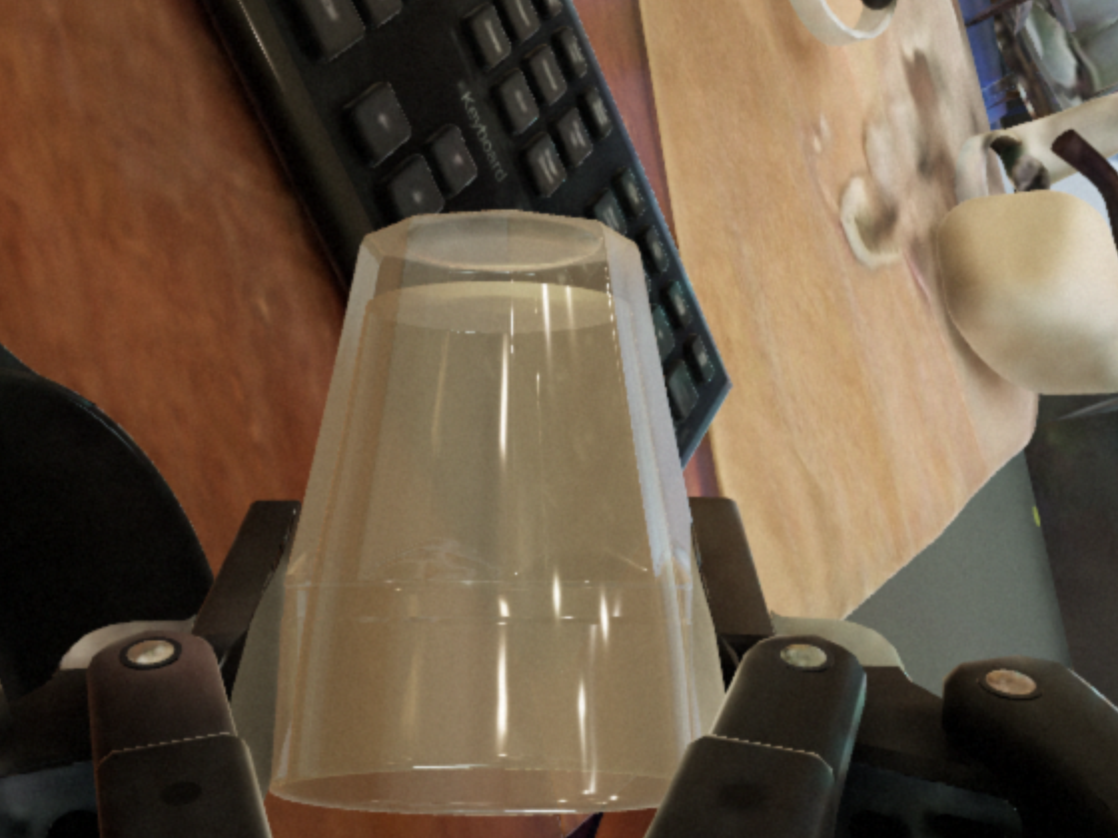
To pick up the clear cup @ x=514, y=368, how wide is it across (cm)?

4.4 cm.

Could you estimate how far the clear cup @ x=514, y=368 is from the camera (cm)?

16.6 cm.

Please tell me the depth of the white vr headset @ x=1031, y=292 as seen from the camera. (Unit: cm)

81.8 cm.

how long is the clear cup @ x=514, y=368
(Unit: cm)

6.4 cm.

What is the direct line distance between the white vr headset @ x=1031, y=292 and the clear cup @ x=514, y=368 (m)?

0.702 m.

